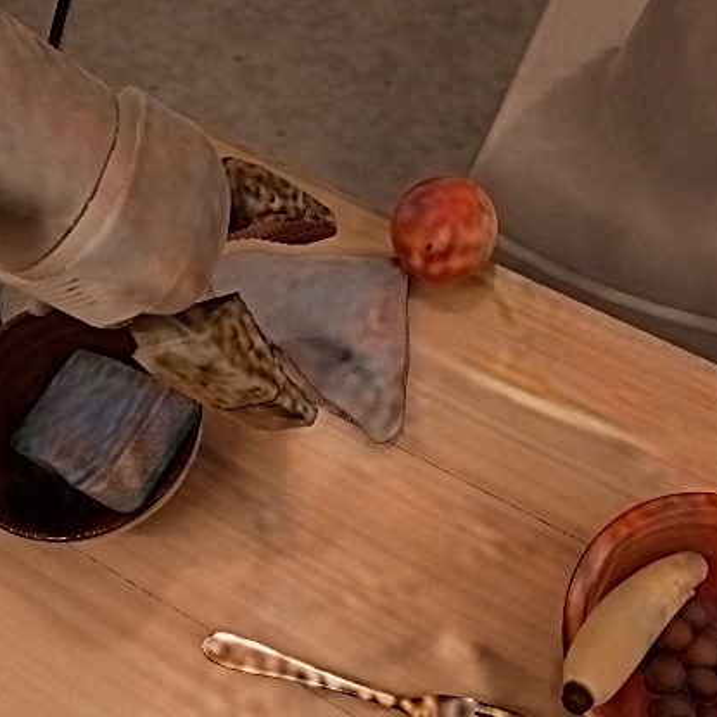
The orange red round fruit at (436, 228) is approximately 6.9 centimeters in width.
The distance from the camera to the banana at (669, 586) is 42.5 centimeters.
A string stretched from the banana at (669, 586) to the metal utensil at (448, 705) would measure 13.9 centimeters.
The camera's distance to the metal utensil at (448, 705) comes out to 45.3 centimeters.
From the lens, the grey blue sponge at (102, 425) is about 43.4 centimeters away.
